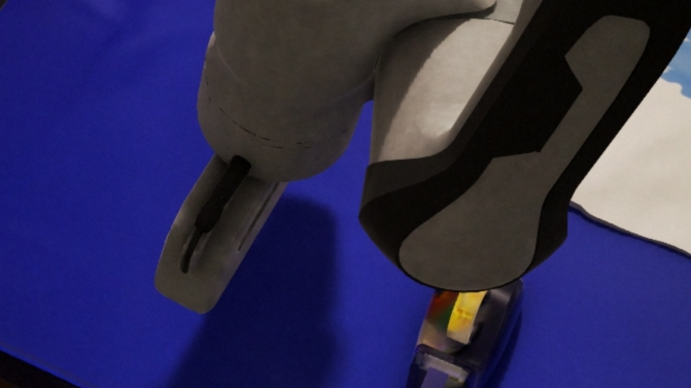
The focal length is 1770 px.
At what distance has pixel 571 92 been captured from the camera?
2.433ft

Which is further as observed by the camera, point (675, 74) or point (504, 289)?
point (675, 74)

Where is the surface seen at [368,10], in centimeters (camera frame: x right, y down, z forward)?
(1.1, -8.5, 82.5)

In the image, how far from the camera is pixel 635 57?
726 mm

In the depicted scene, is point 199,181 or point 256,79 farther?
point 199,181

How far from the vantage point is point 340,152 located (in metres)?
0.96

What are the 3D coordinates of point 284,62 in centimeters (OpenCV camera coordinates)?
(-2.9, -6.3, 84.9)

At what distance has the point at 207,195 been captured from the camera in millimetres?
948

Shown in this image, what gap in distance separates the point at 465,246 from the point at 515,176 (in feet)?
0.17

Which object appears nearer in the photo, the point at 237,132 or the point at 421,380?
the point at 237,132

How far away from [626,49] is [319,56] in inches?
6.90

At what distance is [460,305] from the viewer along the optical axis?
3.403ft

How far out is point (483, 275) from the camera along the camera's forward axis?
0.84 metres

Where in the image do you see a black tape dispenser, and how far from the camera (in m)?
[447, 369], 1.019 m

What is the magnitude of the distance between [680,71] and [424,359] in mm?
301

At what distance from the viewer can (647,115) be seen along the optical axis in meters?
1.17

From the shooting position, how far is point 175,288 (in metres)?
0.97
